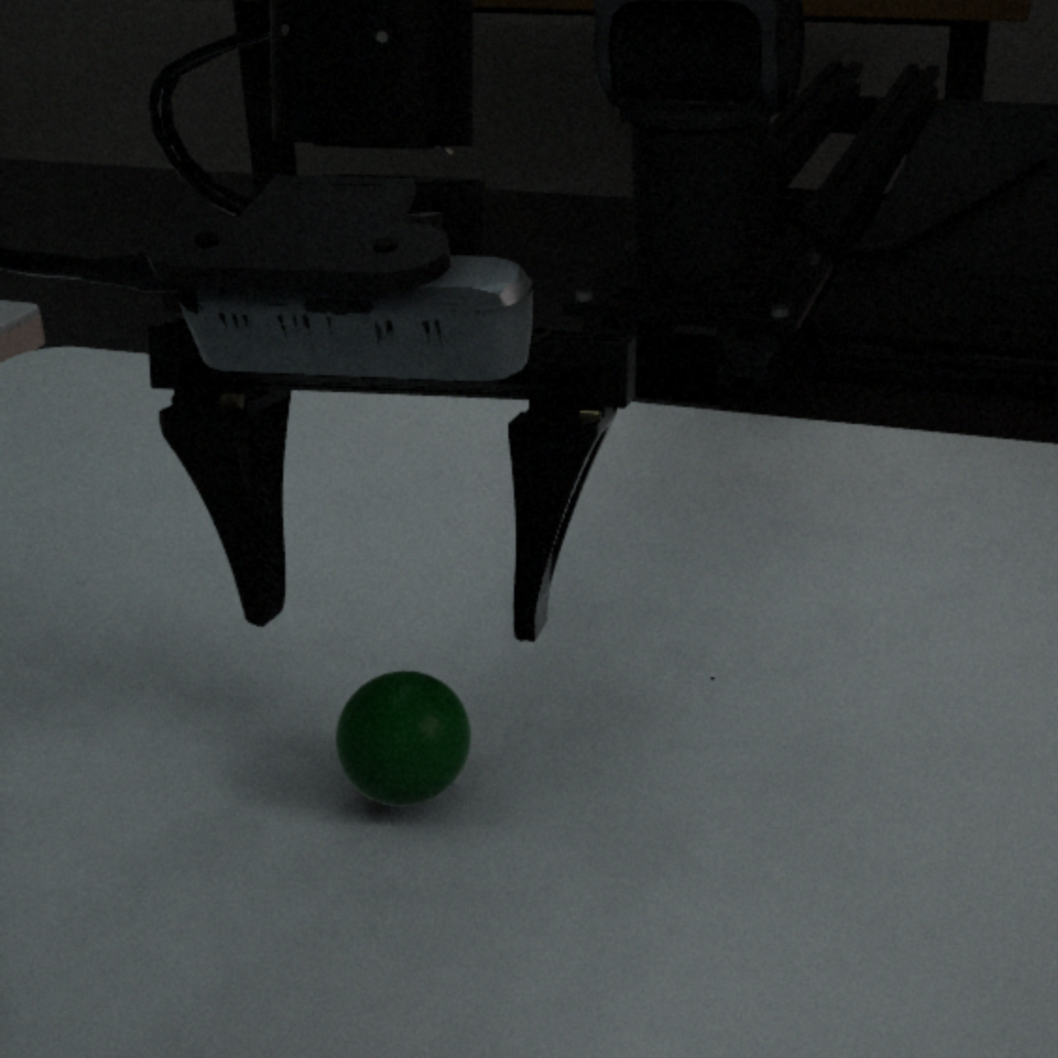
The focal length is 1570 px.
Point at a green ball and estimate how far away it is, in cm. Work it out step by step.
Location: (381, 728)
Endpoints: (403, 671), (403, 806)
Size in the image = 806 - 671 = 135 px
Actual size: about 4.2 cm
Depth = focal length * actual size / size in the image = 1570 * 4.2 / 135 = 48.8 cm
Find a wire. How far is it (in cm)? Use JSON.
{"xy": [908, 242], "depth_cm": 100.3}
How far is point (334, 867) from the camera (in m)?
0.477
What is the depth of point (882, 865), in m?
0.474
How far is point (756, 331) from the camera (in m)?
0.795
